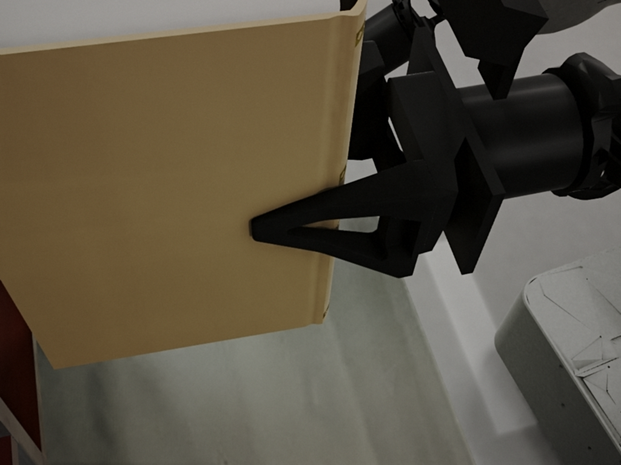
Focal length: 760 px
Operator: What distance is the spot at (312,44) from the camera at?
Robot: Around 256 millimetres
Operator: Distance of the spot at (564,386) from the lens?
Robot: Around 1269 millimetres
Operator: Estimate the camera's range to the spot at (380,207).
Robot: Around 319 millimetres
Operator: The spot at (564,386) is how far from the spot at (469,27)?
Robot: Around 1103 millimetres
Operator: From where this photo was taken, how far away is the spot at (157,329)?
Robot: Around 401 millimetres
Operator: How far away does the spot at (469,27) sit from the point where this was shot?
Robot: Around 283 millimetres
